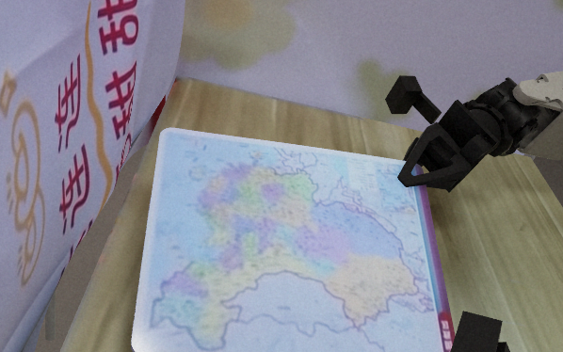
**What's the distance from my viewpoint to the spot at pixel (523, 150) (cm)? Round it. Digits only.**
71

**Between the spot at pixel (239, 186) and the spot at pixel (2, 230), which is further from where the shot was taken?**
spot at pixel (239, 186)

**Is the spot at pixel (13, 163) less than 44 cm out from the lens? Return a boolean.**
True

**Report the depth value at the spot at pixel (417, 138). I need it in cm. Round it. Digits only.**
62

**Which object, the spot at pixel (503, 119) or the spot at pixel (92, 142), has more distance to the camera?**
spot at pixel (503, 119)

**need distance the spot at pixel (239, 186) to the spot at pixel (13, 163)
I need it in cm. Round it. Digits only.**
22

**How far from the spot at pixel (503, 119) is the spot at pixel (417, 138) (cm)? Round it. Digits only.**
11

